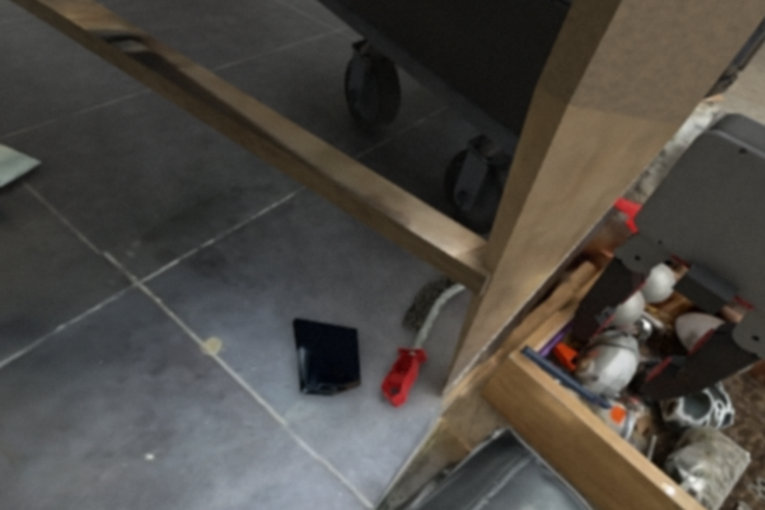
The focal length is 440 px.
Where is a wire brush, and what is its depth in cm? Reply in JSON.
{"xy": [425, 314], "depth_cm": 61.4}
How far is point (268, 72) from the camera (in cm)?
100.8
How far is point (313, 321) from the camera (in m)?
0.590
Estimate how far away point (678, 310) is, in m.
0.684
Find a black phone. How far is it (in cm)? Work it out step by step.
Location: (339, 349)
Endpoints: (297, 358), (358, 354)
Size in the image = sqrt((358 - 297)^2 + (358 - 354)^2) = 61 px
True size: about 7.8 cm
Depth = focal length * true size / size in the image = 440 * 7.8 / 61 = 56.3 cm
